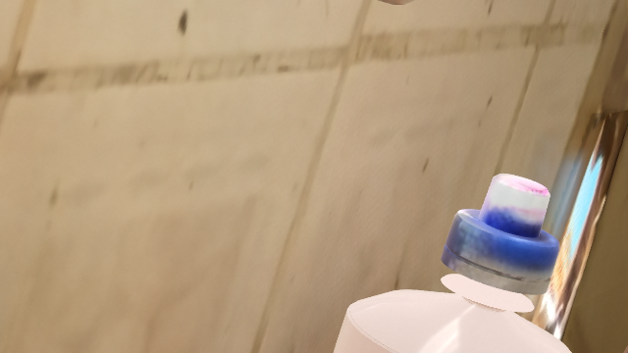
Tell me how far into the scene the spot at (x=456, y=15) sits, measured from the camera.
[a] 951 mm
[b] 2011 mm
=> [a] 951 mm
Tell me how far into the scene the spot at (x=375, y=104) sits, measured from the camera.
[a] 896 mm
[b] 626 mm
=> [a] 896 mm
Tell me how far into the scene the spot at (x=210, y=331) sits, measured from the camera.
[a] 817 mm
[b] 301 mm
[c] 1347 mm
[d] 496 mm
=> [a] 817 mm
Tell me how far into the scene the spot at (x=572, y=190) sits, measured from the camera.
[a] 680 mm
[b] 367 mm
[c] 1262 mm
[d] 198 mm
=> [c] 1262 mm
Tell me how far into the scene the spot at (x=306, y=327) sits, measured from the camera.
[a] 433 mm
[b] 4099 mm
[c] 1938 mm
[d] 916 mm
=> [d] 916 mm
